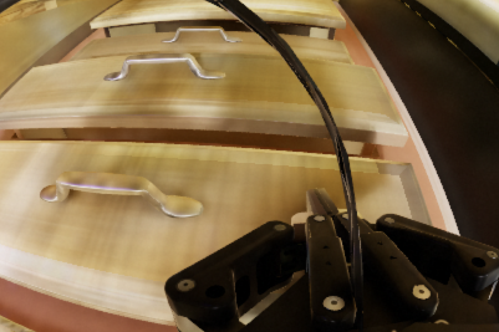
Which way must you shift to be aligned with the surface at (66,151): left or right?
left
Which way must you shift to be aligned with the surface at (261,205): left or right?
left
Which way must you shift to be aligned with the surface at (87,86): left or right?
left
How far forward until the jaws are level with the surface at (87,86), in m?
approx. 0.109m
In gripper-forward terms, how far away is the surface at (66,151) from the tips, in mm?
approx. 42mm
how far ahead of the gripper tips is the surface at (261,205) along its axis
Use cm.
approx. 0.7cm
